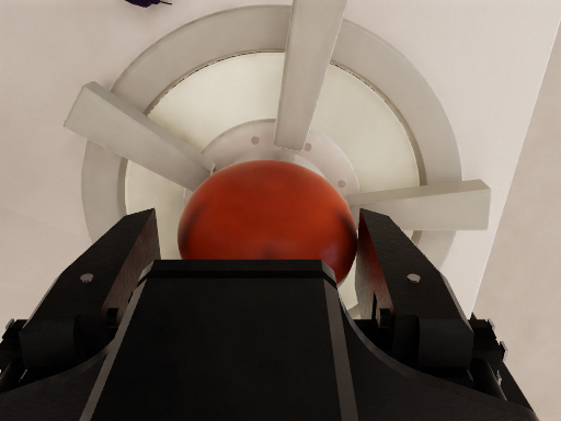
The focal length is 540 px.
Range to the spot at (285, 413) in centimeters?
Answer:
5.3 cm
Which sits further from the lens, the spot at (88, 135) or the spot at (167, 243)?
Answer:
The spot at (167, 243)
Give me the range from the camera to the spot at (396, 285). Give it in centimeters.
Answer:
11.0 cm
